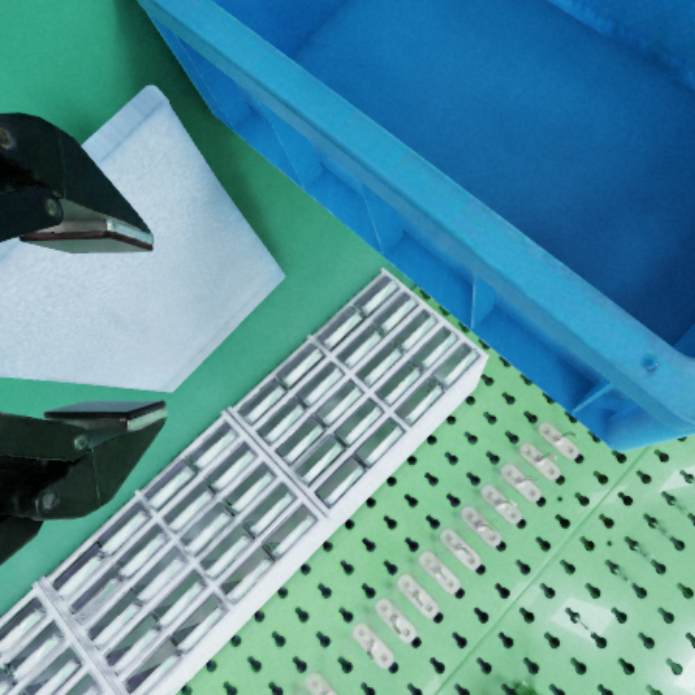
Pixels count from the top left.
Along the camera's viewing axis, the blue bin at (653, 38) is three hundred seven millimetres out.
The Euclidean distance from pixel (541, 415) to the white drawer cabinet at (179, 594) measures six hundred twenty-seven millimetres.
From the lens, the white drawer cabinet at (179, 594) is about six hundred twenty-seven millimetres away.
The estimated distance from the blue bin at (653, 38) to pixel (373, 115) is one hundred eighty-two millimetres.
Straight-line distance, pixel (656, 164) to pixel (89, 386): five hundred twelve millimetres.
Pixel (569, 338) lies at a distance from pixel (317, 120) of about one hundred fifty-three millimetres.
